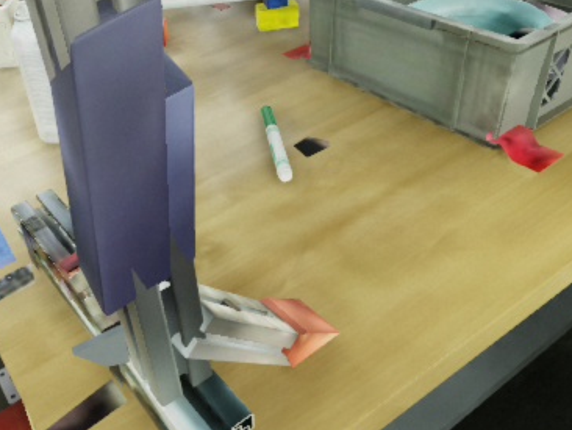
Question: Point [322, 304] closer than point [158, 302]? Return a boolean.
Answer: false

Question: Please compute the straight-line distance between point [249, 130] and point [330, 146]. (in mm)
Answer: 97 mm

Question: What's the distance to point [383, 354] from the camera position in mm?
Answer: 467 mm

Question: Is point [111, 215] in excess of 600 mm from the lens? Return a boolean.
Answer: false

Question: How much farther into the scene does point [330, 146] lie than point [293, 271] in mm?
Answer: 145 mm

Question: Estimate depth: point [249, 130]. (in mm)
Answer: 697 mm

